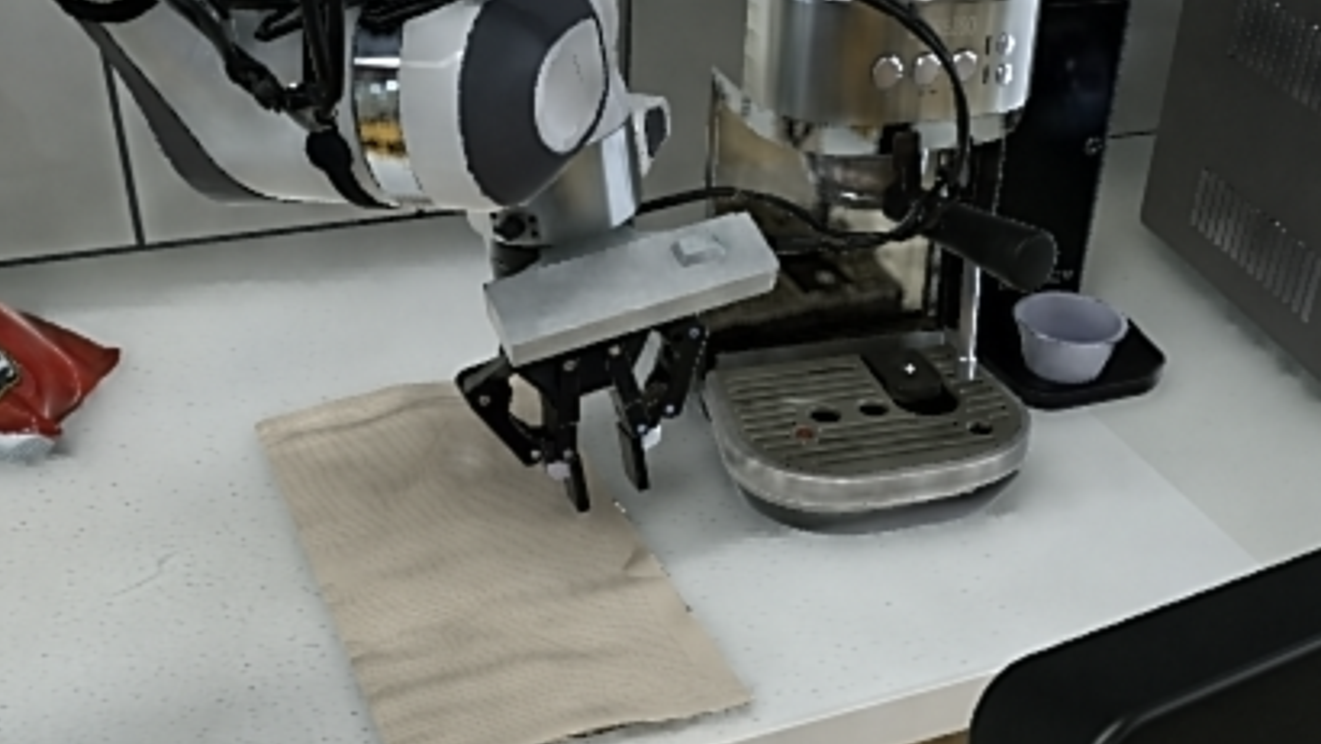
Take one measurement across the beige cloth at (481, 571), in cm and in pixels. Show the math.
Actual span: about 17.6 cm
Opposite edges: (338, 630), (624, 513)
Span in pixels = sqrt((624 - 338)^2 + (630 - 513)^2) = 309 px
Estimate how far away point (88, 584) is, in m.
0.832
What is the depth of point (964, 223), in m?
0.800
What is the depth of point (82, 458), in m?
0.926
